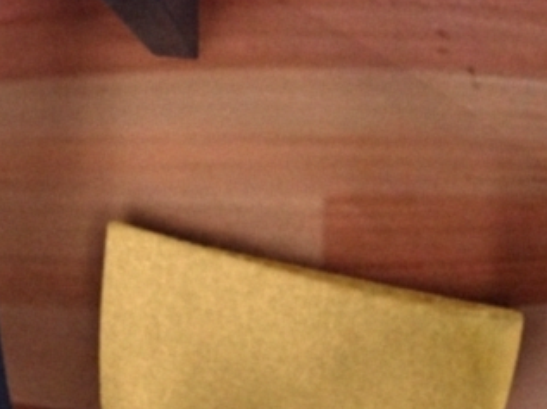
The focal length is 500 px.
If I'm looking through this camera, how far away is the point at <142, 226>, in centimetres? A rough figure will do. 12
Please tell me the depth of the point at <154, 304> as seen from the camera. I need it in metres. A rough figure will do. 0.11
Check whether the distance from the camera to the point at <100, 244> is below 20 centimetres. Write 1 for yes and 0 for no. 1
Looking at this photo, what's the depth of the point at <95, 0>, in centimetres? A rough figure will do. 11
